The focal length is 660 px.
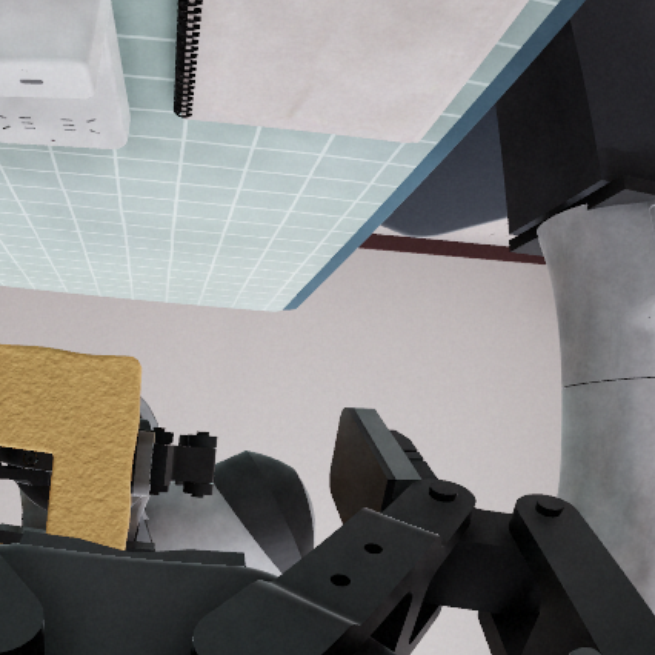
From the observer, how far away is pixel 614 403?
49.0 centimetres

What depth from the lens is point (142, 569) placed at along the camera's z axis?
80mm

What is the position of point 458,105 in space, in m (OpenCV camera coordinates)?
(0.081, -0.127, 0.372)

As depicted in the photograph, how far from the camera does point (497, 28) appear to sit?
0.915 feet

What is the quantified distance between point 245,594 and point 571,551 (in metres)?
0.056

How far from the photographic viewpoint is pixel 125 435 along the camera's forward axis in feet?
0.668

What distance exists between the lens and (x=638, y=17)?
1.770 ft

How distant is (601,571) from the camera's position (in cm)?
9.2

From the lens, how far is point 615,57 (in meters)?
0.515

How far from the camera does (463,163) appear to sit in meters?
1.077

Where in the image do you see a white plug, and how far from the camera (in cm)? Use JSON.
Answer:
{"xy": [59, 31], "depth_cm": 20.0}

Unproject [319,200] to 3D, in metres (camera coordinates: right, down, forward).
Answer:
(-0.006, -0.102, 0.527)
